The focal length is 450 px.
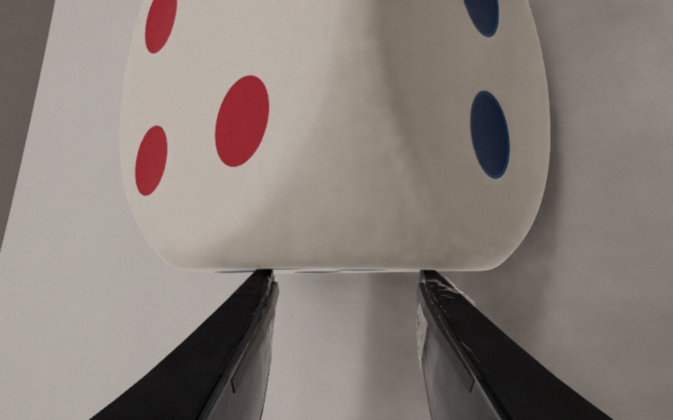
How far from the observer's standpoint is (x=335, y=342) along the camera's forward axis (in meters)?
0.165

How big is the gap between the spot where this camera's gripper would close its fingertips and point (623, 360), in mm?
81

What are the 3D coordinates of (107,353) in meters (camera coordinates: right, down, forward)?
(-0.114, 0.072, 0.224)

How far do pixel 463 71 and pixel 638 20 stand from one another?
9.6 centimetres

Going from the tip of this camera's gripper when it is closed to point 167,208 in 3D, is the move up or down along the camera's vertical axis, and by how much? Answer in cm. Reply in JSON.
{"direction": "up", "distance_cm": 1.7}

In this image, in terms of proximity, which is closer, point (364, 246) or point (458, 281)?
point (364, 246)

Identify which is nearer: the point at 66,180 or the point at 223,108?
the point at 223,108

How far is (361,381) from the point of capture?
0.157 m

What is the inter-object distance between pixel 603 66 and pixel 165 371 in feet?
0.490

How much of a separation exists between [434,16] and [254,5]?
30mm

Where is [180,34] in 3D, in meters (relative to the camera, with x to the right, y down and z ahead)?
(-0.033, -0.037, 0.094)

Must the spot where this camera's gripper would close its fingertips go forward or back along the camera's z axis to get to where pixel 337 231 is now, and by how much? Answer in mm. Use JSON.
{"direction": "back", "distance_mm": 37}

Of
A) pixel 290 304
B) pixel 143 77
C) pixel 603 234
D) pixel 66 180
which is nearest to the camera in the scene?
pixel 143 77

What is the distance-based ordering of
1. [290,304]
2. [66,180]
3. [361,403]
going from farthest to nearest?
[66,180] → [290,304] → [361,403]

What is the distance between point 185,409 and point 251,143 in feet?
0.132

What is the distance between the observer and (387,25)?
0.216 ft

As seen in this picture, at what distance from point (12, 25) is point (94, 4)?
423 mm

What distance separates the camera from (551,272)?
136 mm

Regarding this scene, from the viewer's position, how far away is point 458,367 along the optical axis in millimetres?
73

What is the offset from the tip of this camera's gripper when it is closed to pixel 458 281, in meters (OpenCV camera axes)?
(0.038, 0.007, 0.040)

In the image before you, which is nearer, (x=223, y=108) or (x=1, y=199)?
(x=223, y=108)

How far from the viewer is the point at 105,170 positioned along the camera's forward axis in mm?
260

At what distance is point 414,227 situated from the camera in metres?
0.072

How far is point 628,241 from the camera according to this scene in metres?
0.128

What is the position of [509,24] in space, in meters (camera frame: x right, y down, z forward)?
(0.039, -0.042, 0.101)

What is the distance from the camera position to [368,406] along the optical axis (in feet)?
0.505

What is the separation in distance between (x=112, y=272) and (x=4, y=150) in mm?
504
